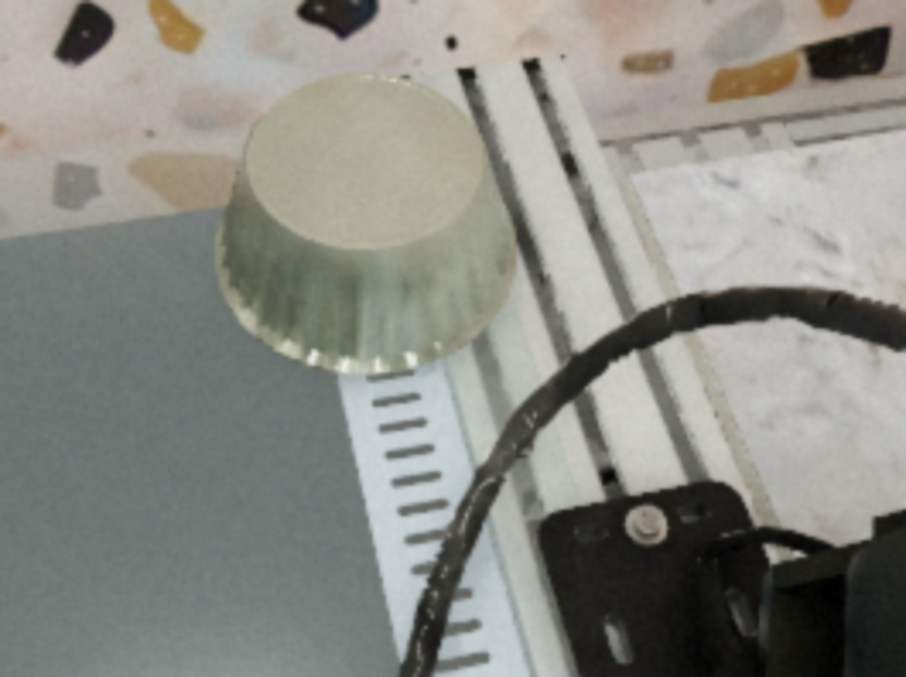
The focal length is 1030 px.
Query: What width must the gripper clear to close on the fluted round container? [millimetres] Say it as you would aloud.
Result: One hundred nine millimetres.
